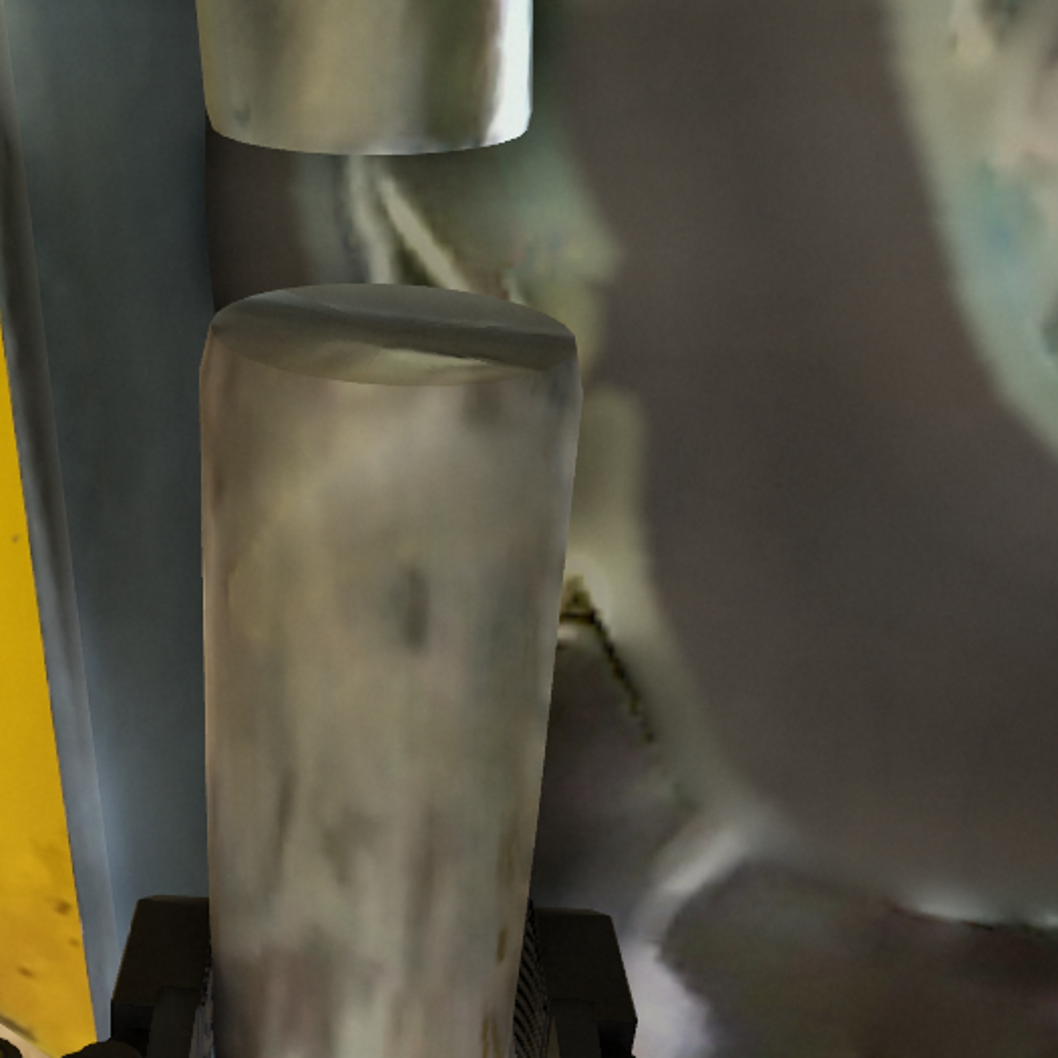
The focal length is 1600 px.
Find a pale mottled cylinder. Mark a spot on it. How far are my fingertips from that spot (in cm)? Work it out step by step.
Where the fingertips would meet: pixel (369, 950), depth ≈ 17.2 cm
Pale mottled cylinder: pixel (350, 610), depth ≈ 13.0 cm
Forward = object depth − fingertip depth = 13.0 − 17.2 = -4.2 cm
Right of the fingertips ≈ -0.2 cm
Down from the fingertips ≈ -3.8 cm
Straight-line distance = √(forward² + right² + down²) = √((-4.2)² + (-0.2)² + (-3.8)²) = 5.7 cm
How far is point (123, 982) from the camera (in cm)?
15.3
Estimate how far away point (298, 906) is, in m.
0.144
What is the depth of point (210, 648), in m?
0.144
